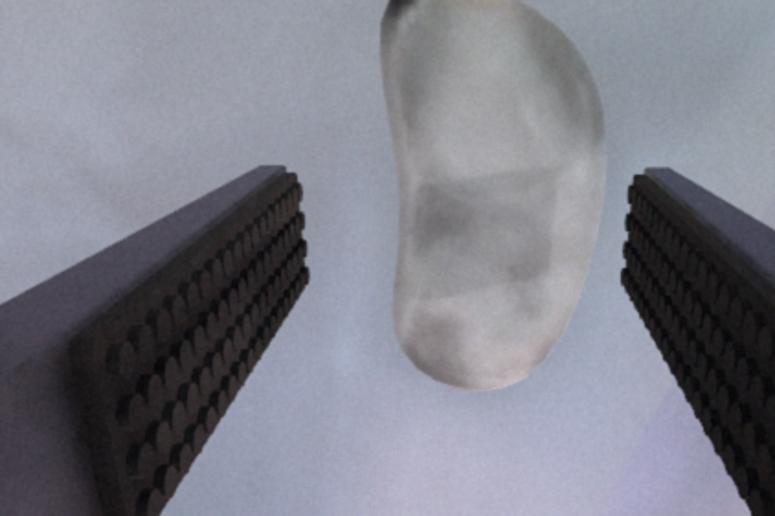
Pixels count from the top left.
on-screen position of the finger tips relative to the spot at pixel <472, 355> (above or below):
above
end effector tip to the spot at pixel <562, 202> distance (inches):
1
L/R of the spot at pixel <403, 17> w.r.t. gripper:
left
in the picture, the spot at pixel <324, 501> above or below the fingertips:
below
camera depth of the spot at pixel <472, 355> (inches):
6
